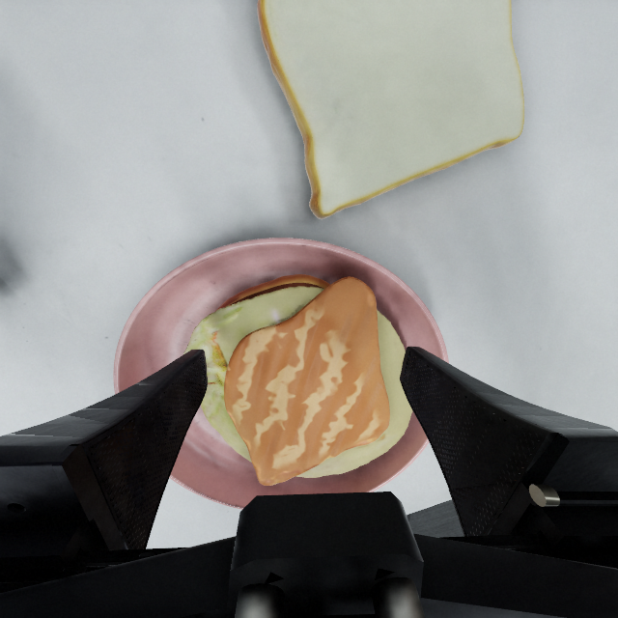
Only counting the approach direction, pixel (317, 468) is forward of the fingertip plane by 2.7 cm.
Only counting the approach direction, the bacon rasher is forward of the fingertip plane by 2.4 cm.
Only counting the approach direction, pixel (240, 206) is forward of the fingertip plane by 5.7 cm.
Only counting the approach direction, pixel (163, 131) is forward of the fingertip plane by 5.8 cm.
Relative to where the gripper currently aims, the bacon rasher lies 0.1 cm to the left and 2.1 cm down.
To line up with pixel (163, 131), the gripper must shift left.
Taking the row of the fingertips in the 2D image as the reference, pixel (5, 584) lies below it.
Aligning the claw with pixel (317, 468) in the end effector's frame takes 1.0 cm to the right and 11.6 cm down.
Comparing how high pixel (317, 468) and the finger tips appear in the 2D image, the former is lower.
